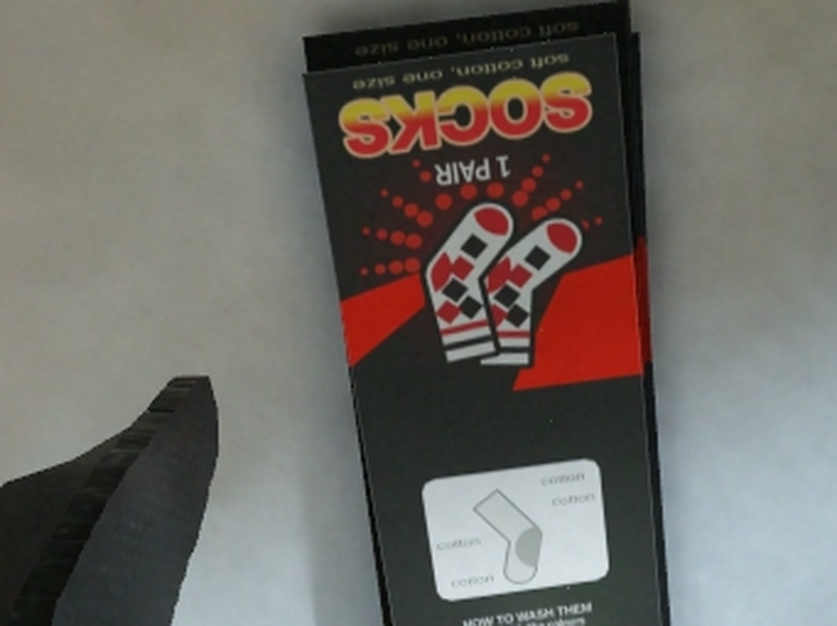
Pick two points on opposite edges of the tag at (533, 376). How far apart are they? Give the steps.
Real size ~ 6.4 cm
Opposite edges: (356, 400), (640, 363)
Size in the image = sqrt((640 - 356)**2 + (400 - 363)**2) = 286 px
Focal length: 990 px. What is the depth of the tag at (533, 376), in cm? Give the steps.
Distance = focal length * real size / size in the image = 990 * 6.4 / 286 = 22.2 cm
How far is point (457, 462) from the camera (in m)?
0.225
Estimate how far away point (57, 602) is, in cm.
7.7
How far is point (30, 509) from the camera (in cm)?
9.4
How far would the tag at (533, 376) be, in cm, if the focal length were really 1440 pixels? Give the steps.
Distance = focal length * real size / size in the image = 1440 * 6.4 / 286 = 32.2 cm
